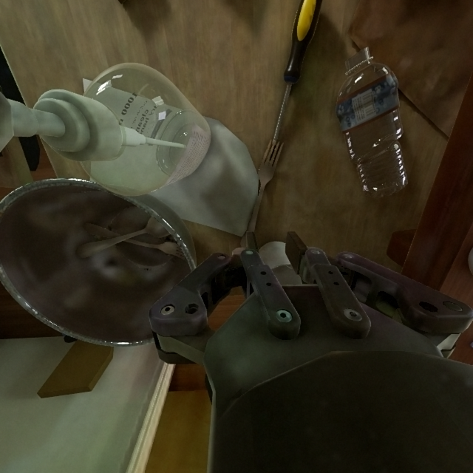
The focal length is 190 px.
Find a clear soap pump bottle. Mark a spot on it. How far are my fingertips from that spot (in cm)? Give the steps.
Where the fingertips would meet: at (270, 241), depth ≈ 16.8 cm
Clear soap pump bottle: at (159, 111), depth ≈ 12.0 cm
Forward = object depth − fingertip depth = 12.0 − 16.8 = -4.8 cm
Right of the fingertips ≈ -8.0 cm
Down from the fingertips ≈ -8.4 cm
Straight-line distance = √(forward² + right² + down²) = √((-4.8)² + (-8.0)² + (-8.4)²) = 12.6 cm
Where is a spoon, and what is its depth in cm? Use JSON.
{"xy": [155, 228], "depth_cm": 33.1}
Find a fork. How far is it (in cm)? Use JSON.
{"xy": [264, 175], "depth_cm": 31.4}
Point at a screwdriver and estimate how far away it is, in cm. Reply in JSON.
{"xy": [310, 18], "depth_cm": 21.8}
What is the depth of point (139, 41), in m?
0.249
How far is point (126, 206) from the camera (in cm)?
33.5
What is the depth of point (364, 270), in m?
0.104
